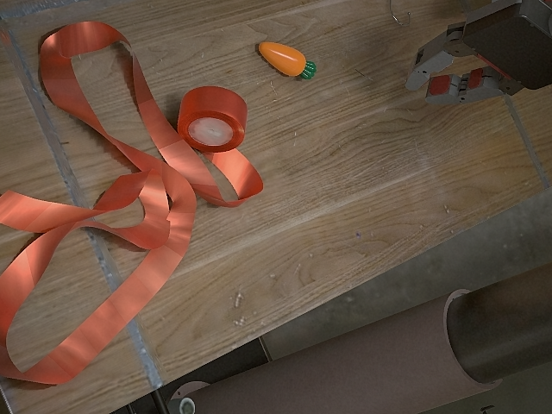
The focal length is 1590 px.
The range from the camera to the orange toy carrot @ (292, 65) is 7 ft.
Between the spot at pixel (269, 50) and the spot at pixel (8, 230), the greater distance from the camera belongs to the spot at pixel (269, 50).
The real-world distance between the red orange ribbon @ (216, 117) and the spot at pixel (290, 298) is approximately 1 ft.
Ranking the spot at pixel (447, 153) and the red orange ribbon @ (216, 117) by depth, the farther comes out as the spot at pixel (447, 153).
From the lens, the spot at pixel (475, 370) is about 8 ft away.
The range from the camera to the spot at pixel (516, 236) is 10 ft.
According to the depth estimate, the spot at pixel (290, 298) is 7 ft from the camera.
